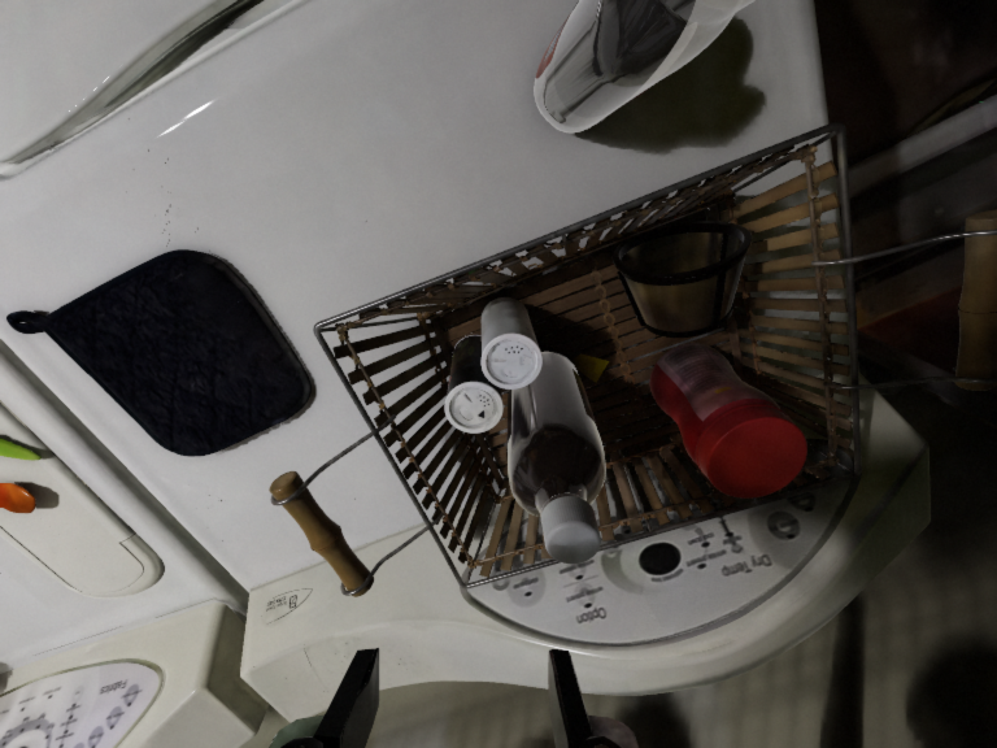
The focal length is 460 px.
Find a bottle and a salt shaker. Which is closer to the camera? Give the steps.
Bottle: at (547, 460), depth ≈ 27.1 cm
Salt shaker: at (506, 325), depth ≈ 31.1 cm
Compare the depths: 27.1 < 31.1
Closer to the camera: bottle
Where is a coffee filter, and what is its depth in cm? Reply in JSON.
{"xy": [688, 288], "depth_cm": 29.0}
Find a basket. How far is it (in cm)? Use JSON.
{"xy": [983, 309], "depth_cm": 26.2}
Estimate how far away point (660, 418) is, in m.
0.425
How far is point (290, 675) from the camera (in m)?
0.474
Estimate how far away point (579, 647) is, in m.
0.371
